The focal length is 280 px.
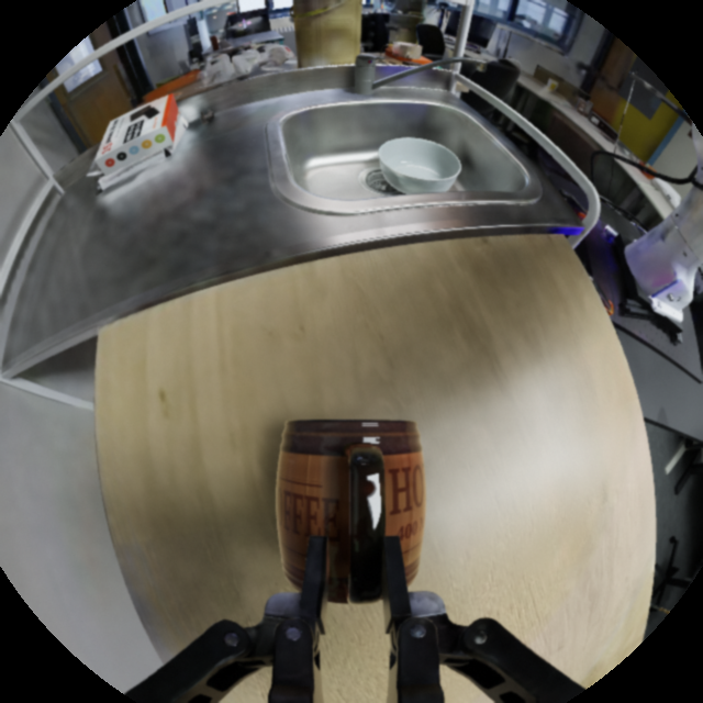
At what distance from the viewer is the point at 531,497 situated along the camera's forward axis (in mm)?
203

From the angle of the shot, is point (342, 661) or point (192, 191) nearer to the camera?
point (342, 661)

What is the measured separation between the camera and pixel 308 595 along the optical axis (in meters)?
0.068

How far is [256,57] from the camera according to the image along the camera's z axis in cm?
63.5

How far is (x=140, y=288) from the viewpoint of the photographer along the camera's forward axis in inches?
10.92

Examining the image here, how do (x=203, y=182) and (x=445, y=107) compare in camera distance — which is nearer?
(x=203, y=182)

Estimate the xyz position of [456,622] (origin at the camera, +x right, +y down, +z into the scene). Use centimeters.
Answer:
(9.6, 24.9, 16.3)

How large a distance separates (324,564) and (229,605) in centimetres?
20.3

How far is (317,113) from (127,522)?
0.733m

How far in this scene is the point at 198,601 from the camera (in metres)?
0.164

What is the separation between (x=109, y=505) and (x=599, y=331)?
1.971 feet

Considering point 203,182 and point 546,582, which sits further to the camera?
point 203,182

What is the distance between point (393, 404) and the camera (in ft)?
0.764

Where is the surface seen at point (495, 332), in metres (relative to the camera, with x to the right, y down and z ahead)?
(0.143, -0.019, 0.257)

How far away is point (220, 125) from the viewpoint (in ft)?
1.363

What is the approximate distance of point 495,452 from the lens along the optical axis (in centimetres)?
21.9

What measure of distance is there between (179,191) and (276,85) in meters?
0.382
